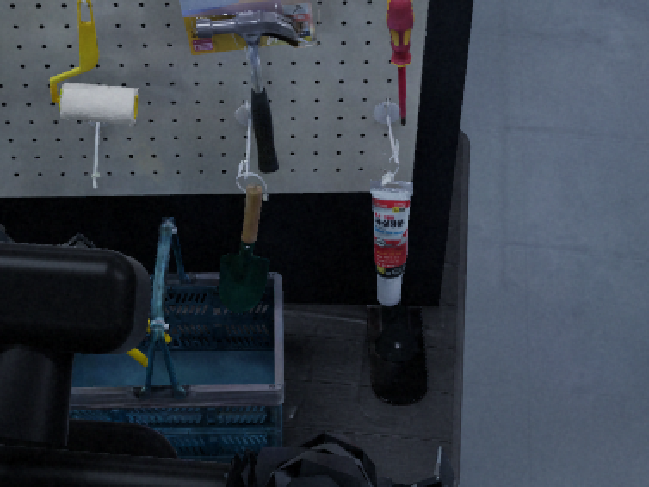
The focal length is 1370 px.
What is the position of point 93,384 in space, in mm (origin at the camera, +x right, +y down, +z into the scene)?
(-315, 192, 1885)

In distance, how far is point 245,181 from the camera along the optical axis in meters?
1.758

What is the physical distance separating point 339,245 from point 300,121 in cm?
27.3

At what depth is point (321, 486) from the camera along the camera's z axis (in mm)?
985

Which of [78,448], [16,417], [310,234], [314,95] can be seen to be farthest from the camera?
[310,234]

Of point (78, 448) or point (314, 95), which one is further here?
point (314, 95)

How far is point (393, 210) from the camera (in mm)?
1674

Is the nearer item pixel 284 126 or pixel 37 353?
pixel 37 353

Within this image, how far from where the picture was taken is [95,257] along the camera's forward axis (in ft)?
3.294

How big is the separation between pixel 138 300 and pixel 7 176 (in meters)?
0.763

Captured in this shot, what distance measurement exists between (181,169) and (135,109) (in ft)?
0.704

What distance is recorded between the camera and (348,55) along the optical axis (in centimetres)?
162.0

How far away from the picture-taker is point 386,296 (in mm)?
1777

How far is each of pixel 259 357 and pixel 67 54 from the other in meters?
0.543

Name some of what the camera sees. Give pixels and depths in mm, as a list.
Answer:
- yellow handled paint roller (78, 109): 1524 mm
- green garden trowel (250, 286): 1763 mm

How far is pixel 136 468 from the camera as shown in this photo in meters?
1.048

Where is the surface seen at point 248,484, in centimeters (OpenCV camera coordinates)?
(-5.6, 17.8, 102.5)

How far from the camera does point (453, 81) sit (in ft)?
5.598
